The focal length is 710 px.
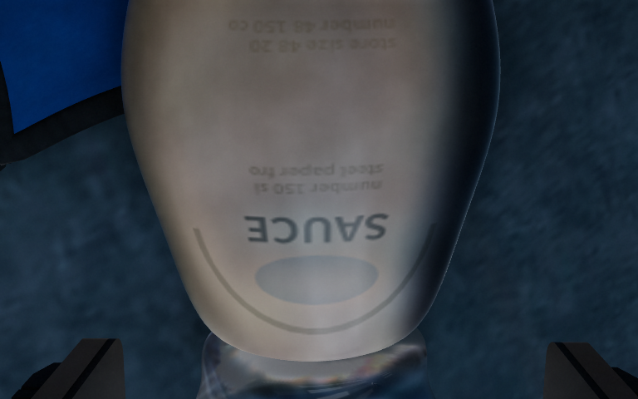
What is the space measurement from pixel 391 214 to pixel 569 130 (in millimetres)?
71

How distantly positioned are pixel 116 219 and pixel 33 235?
1.07 inches

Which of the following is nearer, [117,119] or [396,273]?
[396,273]

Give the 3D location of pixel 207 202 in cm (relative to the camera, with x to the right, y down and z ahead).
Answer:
(-2.6, 0.1, 16.8)

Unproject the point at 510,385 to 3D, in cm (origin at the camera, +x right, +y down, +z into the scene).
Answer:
(6.4, 6.2, 23.8)

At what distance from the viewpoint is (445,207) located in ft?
0.574

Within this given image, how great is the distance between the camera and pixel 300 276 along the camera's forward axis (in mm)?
172

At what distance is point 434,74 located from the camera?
0.523ft

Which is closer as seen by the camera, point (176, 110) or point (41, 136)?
point (176, 110)

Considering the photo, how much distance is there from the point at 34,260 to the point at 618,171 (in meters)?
0.181

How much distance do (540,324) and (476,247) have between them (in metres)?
0.036

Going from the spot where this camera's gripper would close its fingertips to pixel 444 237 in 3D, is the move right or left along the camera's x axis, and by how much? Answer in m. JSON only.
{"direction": "right", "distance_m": 0.029}

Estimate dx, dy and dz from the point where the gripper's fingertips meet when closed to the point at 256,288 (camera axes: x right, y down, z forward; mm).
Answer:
(-18, -15, 25)

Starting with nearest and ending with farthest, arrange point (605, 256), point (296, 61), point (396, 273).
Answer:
point (296, 61)
point (396, 273)
point (605, 256)

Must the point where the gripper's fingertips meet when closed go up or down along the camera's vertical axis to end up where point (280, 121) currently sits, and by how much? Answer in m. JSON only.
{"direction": "up", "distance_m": 0.053}

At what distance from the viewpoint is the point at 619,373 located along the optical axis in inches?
5.27

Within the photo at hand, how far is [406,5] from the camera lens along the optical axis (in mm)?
154

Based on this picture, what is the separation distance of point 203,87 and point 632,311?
15.6cm

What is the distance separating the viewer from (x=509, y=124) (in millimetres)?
206

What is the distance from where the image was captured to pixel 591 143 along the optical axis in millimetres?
208

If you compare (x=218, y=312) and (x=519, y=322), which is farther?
(x=519, y=322)

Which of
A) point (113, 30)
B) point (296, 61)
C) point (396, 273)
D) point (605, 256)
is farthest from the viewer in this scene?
point (605, 256)

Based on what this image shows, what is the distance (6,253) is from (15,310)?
0.020 metres

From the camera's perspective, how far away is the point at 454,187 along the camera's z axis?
0.569 ft

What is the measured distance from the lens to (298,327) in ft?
0.587

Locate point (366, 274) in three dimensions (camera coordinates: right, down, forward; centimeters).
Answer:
(1.2, 1.8, 17.4)

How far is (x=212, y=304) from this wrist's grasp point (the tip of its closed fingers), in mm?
46
